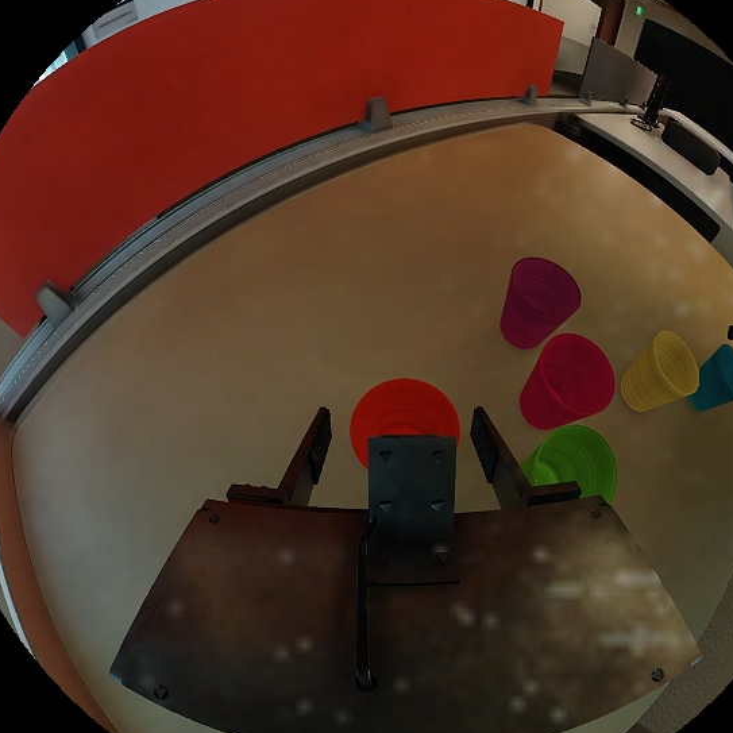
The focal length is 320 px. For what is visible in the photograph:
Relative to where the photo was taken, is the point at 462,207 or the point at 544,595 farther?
the point at 462,207

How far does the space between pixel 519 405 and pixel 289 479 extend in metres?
0.246

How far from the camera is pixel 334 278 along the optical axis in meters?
0.386

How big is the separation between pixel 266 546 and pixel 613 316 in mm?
461

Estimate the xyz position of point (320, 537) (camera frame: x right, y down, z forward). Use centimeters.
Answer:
(-1.6, 5.7, 9.5)

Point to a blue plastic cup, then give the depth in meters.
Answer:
(732, 373), 0.216 meters

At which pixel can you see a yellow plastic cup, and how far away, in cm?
(664, 382), 20.9 cm

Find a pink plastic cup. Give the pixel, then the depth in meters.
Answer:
(587, 378), 0.247 meters

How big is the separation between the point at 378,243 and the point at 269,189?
0.769 ft

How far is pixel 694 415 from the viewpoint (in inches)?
10.12

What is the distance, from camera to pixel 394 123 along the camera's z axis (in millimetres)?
532

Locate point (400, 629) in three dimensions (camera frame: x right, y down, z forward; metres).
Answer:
(0.007, 0.068, 0.062)

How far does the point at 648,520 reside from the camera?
8.49 inches

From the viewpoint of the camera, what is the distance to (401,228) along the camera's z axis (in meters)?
0.423

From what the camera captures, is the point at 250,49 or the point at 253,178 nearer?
the point at 250,49

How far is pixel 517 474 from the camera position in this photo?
0.433 feet

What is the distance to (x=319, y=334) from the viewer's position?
0.350 meters

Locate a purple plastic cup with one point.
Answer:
(544, 280)

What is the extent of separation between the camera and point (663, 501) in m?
0.220

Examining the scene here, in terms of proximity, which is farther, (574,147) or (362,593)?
(574,147)

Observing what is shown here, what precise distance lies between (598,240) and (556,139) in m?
0.493
